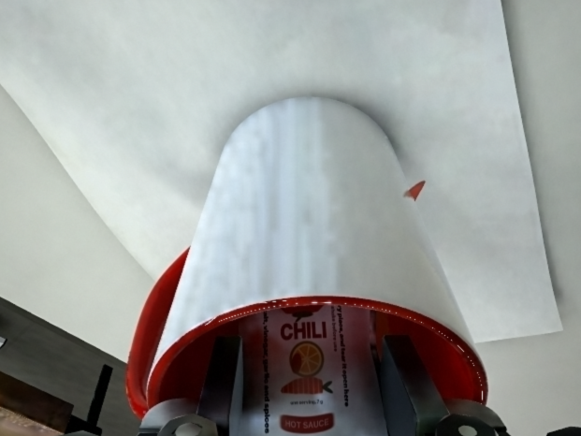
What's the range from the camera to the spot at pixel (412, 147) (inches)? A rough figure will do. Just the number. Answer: 8
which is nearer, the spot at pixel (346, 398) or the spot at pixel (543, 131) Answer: spot at pixel (346, 398)
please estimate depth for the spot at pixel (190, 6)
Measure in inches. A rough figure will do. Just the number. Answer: 7
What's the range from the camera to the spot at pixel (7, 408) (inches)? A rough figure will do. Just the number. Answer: 23
